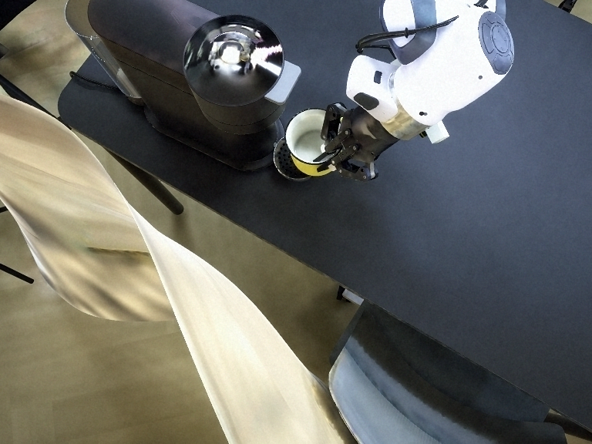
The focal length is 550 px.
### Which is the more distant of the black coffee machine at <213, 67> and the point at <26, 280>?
the point at <26, 280>

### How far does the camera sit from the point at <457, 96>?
25.1 inches

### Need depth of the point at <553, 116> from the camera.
39.7 inches

